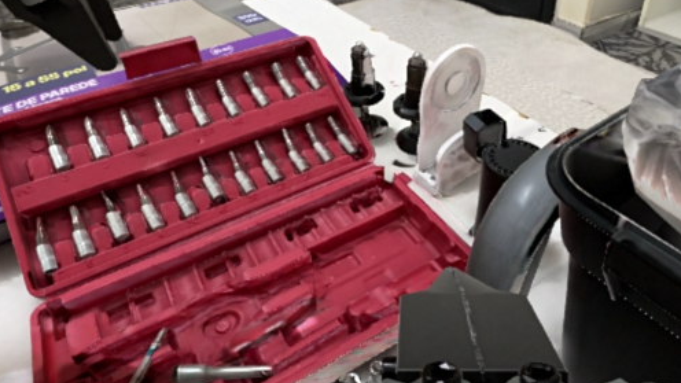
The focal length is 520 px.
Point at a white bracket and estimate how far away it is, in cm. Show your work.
Position in the image: (446, 91)
Opposite edges: (446, 191), (454, 46)
Size in the image = sqrt((454 - 446)^2 + (191 - 46)^2) = 145 px
Real size: about 11.1 cm
Depth = focal length * real size / size in the image = 520 * 11.1 / 145 = 39.8 cm
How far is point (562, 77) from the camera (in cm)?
160.3
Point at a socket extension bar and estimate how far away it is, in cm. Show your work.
Position in the image: (235, 372)
Opposite edges: (170, 375), (274, 374)
Size in the image = sqrt((274 - 170)^2 + (375 - 374)^2) = 104 px
Real size: about 5.1 cm
Depth = focal length * real size / size in the image = 520 * 5.1 / 104 = 25.5 cm
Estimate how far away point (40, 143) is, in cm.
34.8
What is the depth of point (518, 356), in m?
0.077
